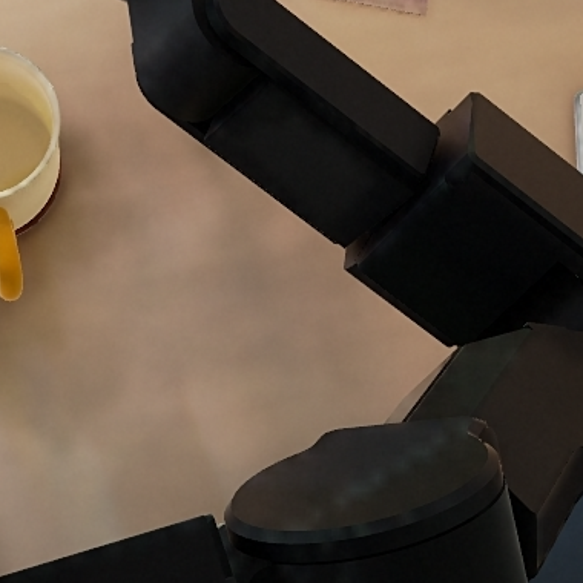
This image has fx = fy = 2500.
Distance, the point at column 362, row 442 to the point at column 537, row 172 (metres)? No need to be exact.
0.3

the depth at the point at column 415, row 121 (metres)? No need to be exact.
1.3

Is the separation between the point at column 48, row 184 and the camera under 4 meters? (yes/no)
yes

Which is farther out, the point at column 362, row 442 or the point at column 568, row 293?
point at column 568, row 293

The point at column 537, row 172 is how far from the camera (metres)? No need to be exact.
1.4

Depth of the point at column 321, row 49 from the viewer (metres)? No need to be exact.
1.3

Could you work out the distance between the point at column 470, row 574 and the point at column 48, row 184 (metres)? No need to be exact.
0.5

